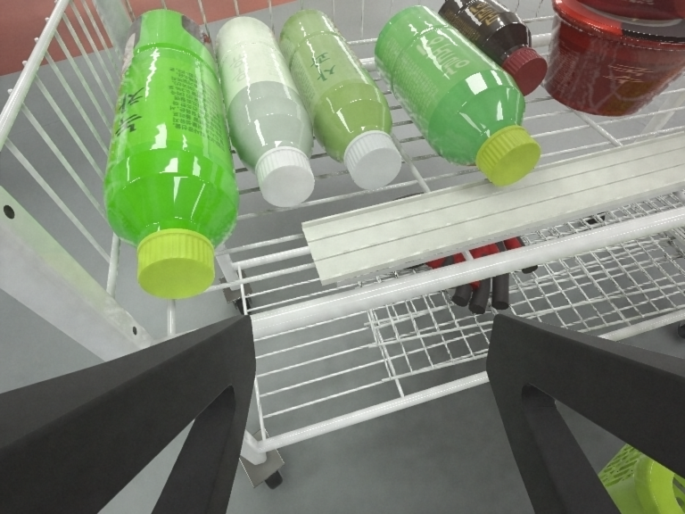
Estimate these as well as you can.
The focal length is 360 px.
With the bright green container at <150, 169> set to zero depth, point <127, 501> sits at 11 inches.
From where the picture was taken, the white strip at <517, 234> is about 8 inches away.
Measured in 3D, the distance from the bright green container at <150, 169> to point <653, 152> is 13 inches.
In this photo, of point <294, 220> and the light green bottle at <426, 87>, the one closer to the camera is the light green bottle at <426, 87>.
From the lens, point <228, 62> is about 10 inches away.
